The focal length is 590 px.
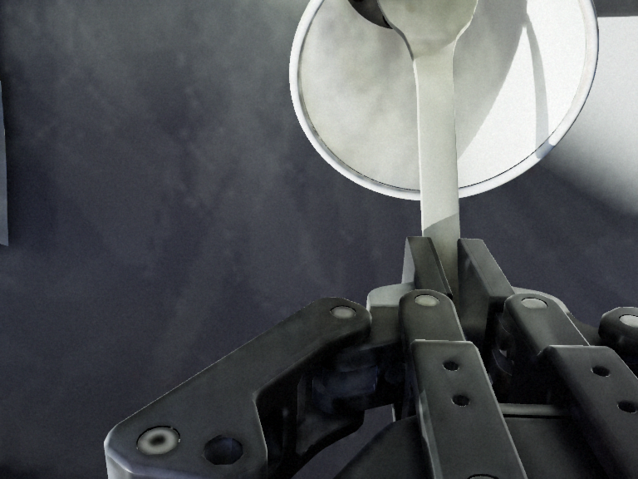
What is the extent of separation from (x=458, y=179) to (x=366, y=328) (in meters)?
0.101

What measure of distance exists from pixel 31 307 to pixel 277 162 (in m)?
0.224

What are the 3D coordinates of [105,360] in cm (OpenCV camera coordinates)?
(-16.9, 9.5, 46.6)

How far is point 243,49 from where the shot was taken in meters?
0.287

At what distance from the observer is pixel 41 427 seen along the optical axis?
1.767ft

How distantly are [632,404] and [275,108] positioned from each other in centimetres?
24.9

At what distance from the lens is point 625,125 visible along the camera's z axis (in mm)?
311

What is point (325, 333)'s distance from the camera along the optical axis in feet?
0.371

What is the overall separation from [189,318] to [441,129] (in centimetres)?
29.5

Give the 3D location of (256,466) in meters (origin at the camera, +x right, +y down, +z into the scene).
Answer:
(-0.009, 0.031, 0.081)

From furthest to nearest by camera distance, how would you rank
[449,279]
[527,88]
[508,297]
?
[527,88] > [449,279] > [508,297]

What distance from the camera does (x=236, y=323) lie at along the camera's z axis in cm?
43.1

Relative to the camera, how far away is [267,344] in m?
0.109

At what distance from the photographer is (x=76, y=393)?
0.500m

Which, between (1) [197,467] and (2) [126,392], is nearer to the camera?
(1) [197,467]

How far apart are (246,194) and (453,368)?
0.864 feet

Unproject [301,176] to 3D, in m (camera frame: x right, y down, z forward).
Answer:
(-0.010, -0.036, 0.339)

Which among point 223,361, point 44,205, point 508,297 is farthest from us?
point 44,205

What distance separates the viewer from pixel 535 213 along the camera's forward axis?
0.353 meters

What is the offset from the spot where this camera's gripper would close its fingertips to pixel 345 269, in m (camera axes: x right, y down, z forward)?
(-0.017, 0.010, 0.218)

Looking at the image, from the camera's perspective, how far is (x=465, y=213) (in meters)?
0.354

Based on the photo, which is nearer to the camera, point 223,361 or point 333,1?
point 223,361

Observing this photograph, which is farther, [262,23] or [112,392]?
[112,392]

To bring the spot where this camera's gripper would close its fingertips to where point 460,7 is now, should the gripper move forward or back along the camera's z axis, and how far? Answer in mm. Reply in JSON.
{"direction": "forward", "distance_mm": 39}

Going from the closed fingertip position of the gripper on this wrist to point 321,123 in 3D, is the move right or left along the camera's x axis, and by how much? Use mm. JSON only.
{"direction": "left", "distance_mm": 34}

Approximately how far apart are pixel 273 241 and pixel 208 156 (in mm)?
72

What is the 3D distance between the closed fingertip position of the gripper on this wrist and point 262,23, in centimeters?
16.6
